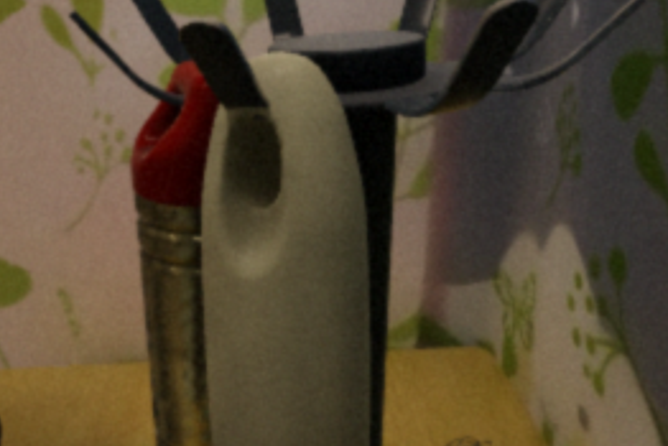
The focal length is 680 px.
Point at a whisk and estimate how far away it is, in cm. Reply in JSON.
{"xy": [302, 296], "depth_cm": 9.1}
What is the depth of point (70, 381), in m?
0.746
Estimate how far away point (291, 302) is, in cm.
9.1
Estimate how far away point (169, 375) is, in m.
0.123
